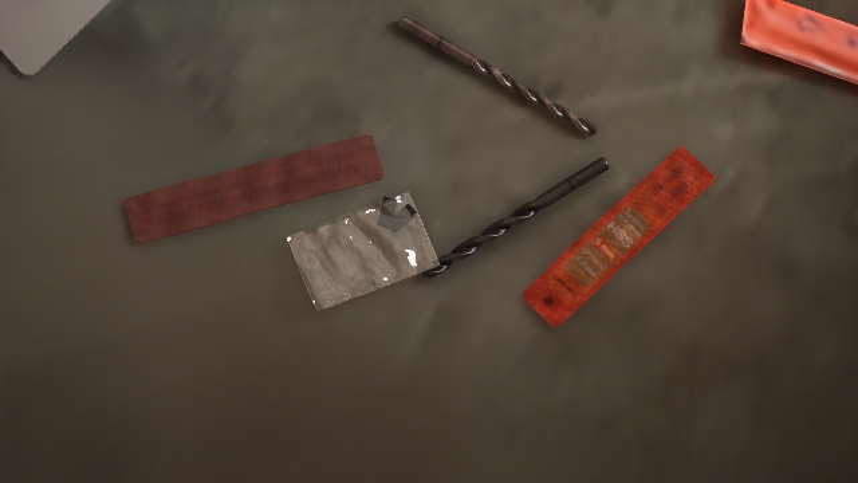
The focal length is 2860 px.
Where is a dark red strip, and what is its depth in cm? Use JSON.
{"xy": [165, 218], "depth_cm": 130.1}
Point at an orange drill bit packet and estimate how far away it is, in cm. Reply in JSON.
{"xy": [645, 213], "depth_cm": 131.3}
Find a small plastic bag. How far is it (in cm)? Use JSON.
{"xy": [334, 266], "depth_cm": 129.1}
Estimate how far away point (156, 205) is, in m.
1.302
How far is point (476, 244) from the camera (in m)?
1.303
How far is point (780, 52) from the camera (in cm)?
133.8
